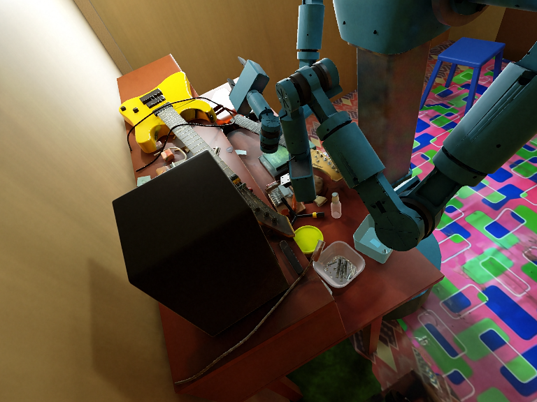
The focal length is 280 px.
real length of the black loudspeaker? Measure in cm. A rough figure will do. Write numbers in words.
Twenty-eight centimetres
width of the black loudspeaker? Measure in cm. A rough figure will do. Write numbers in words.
Sixteen centimetres
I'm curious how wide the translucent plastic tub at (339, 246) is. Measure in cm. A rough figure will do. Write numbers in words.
Eleven centimetres
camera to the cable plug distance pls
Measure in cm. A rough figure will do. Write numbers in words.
Fifty-two centimetres
